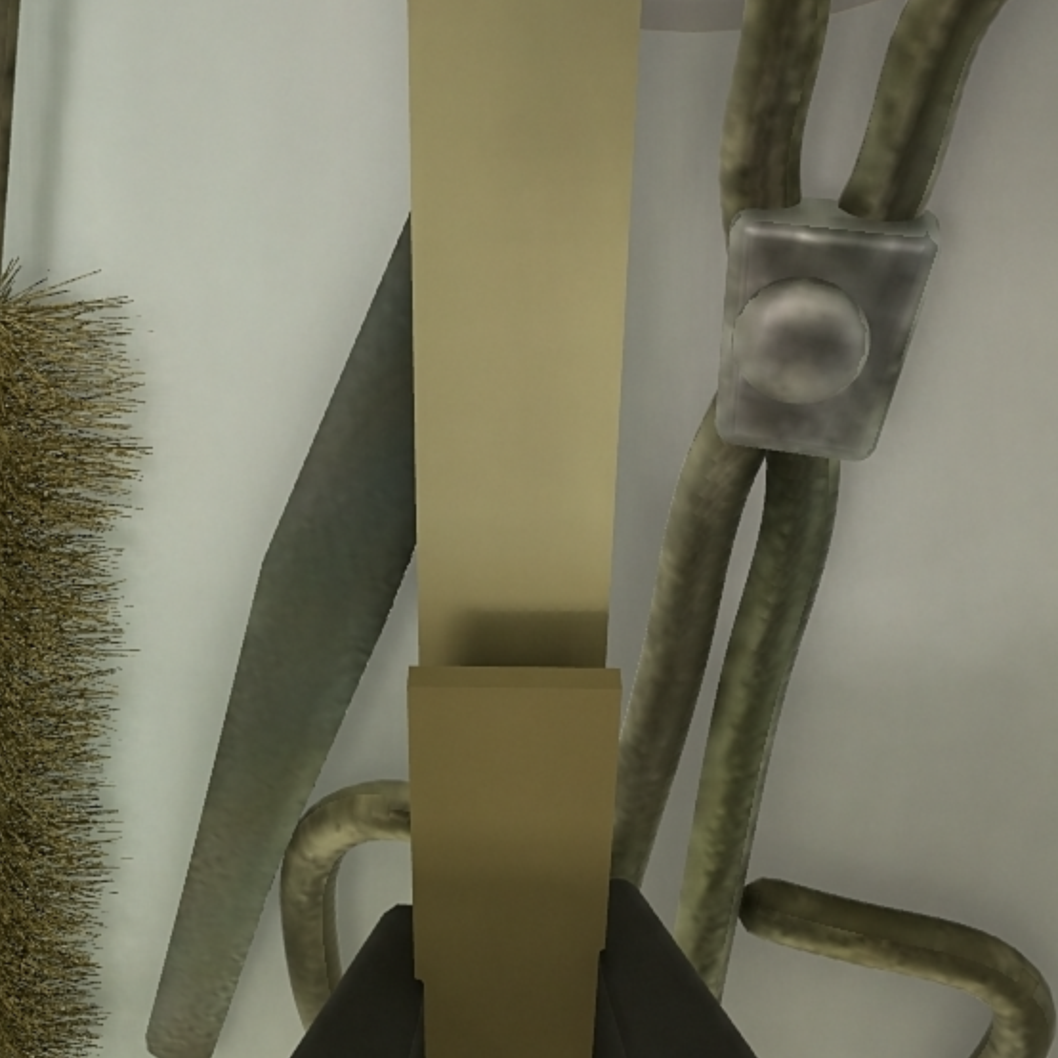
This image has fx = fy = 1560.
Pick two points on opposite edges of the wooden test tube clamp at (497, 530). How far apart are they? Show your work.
True size ≈ 1.2 cm
Opposite edges: (416, 530), (612, 530)
Size in pixels = 612 − 416 = 196 px
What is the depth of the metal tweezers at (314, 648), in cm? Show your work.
True size ≈ 1.0 cm
Opposite edges: (248, 622), (364, 669)
Size in pixels = √((364 − 248)² + (669 − 622)²) = 125 px
Depth = focal length × true size ÷ size in pixels = 1560 × 1.0 ÷ 125 = 12.5 cm
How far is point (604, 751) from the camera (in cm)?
8.6
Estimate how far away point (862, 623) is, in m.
0.123
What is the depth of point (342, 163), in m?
0.114
